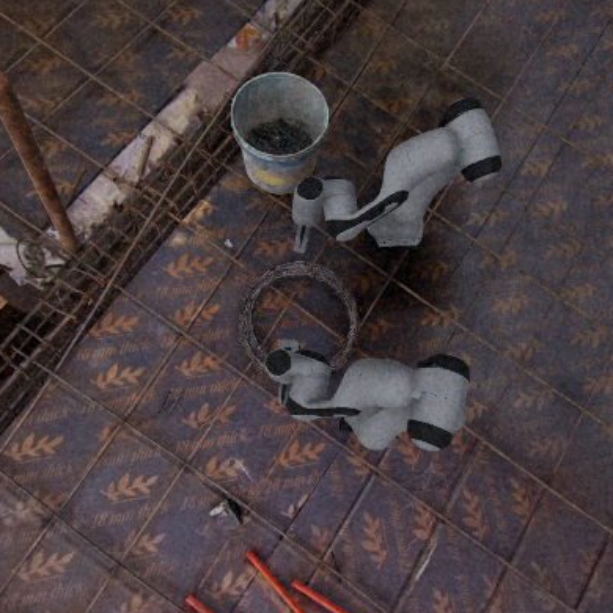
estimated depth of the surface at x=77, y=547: 1.68 meters.
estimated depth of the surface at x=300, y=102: 1.84 meters.
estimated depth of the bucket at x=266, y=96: 1.83 meters.
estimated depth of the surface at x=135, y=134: 2.01 meters.
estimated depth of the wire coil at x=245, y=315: 1.85 meters.
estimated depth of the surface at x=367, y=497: 1.78 meters.
